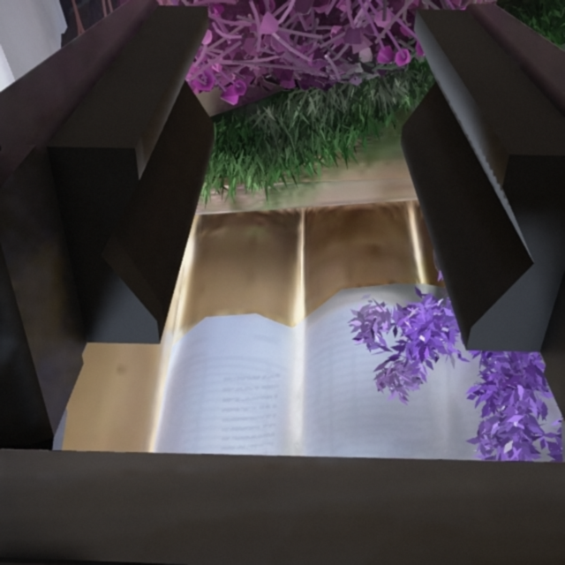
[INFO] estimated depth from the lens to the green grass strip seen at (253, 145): 35.7 centimeters
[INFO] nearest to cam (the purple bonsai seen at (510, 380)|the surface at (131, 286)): the surface at (131, 286)
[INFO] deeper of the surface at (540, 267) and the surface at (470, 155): the surface at (470, 155)
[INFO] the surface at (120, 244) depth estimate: 6.6 centimeters
